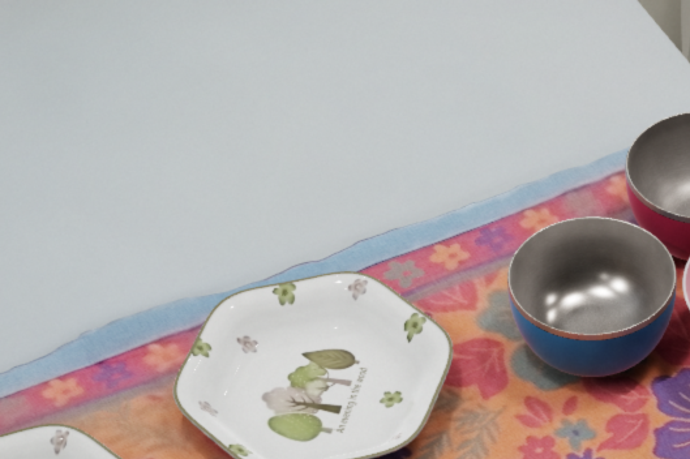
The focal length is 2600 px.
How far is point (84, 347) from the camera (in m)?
1.948
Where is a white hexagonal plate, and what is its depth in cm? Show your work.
Position in the image: (264, 381)
Opposite edges: (174, 400), (452, 346)
Span in pixels = sqrt((452 - 174)^2 + (400 - 346)^2) = 283 px
Real span: about 20.3 cm
Depth = focal length * real span / span in pixels = 2600 * 20.3 / 283 = 186.5 cm
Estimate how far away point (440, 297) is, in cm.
196.7
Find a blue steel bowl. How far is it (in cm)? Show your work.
Position in the image: (575, 316)
Opposite edges: (508, 296), (675, 296)
Span in pixels = 675 - 508 = 167 px
Real span: about 12.0 cm
Depth = focal length * real span / span in pixels = 2600 * 12.0 / 167 = 186.8 cm
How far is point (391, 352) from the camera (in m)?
1.915
